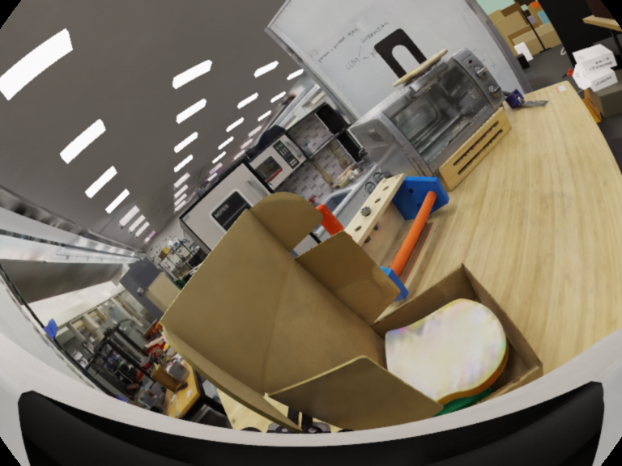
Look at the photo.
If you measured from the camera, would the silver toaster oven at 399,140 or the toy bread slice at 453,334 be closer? the toy bread slice
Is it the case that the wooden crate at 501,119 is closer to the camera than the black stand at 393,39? yes
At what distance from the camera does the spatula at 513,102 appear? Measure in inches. roughly 21.8in
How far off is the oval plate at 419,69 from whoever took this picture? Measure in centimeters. roughly 54.5cm
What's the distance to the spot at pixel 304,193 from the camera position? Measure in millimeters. roughly 1228mm
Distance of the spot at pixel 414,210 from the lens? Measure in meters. roughly 0.534m
